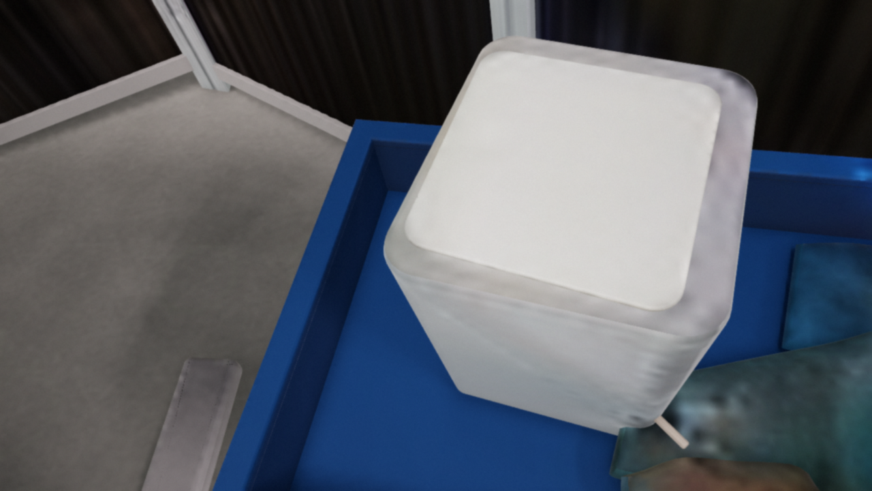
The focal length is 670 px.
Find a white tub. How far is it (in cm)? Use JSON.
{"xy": [591, 219], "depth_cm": 24.9}
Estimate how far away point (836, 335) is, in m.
0.357
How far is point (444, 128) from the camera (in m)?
0.288
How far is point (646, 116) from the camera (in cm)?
27.2
